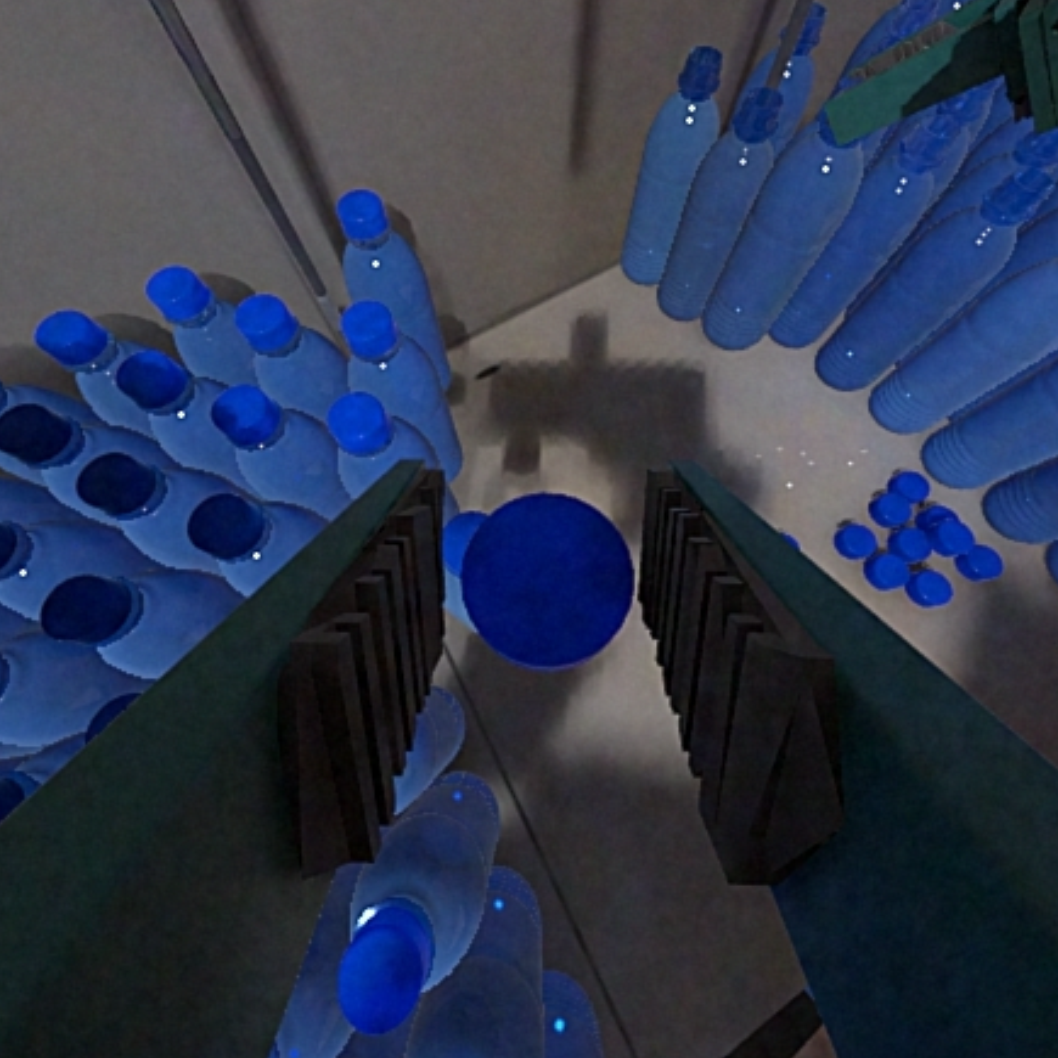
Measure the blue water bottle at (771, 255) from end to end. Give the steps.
Physical size ≈ 16.5 cm
Endpoints: (719, 347), (836, 143)
Size in pixels = √((836 − 719)² + (347 − 143)²) = 235 px
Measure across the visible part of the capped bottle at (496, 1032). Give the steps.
Physical size ≈ 5.4 cm
Endpoints: (413, 1016), (544, 1042)
Size in pixels = √((544 − 413)² + (1042 − 1016)²) = 134 px
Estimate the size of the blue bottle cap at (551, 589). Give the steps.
Physical size ≈ 2.8 cm
Endpoints: (507, 501), (587, 661)
Size in pixels = √((587 − 507)² + (661 − 501)²) = 179 px
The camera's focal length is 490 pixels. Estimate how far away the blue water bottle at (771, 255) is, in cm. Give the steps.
Depth = focal length × physical size / size in pixels = 490 × 16.5 / 235 = 34.4 cm
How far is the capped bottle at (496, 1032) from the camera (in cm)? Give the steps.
Depth = focal length × physical size / size in pixels = 490 × 5.4 / 134 = 19.7 cm
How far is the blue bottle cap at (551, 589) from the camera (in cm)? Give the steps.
Depth = focal length × physical size / size in pixels = 490 × 2.8 / 179 = 7.7 cm
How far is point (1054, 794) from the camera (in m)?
0.02
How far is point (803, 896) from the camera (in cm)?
3.6
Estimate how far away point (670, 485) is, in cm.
6.6
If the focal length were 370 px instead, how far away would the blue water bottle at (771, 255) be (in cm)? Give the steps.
Depth = focal length × physical size / size in pixels = 370 × 16.5 / 235 = 26.0 cm
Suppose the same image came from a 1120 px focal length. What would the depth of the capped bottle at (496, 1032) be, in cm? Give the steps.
Depth = focal length × physical size / size in pixels = 1120 × 5.4 / 134 = 45.1 cm
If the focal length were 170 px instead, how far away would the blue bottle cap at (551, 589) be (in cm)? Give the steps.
Depth = focal length × physical size / size in pixels = 170 × 2.8 / 179 = 2.7 cm
